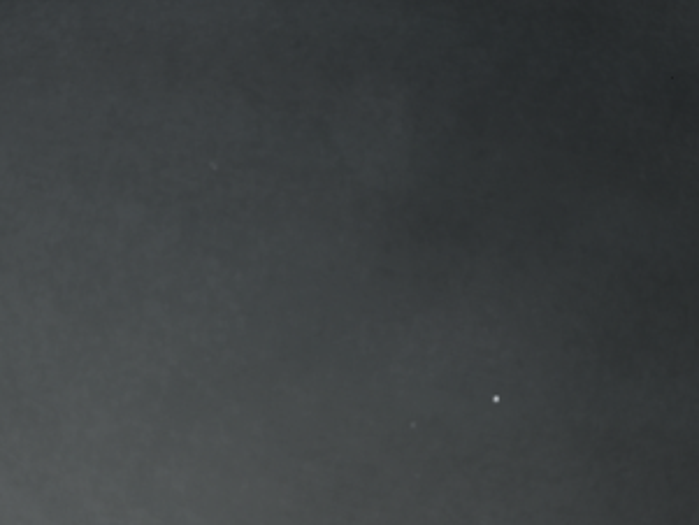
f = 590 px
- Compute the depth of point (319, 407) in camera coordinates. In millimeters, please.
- approximately 272 millimeters
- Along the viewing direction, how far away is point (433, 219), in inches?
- approximately 11.3 inches
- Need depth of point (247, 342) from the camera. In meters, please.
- approximately 0.272 meters
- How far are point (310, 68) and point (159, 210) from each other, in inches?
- approximately 4.1 inches
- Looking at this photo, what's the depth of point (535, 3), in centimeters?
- approximately 30.8 centimeters
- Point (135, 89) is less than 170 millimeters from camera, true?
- no
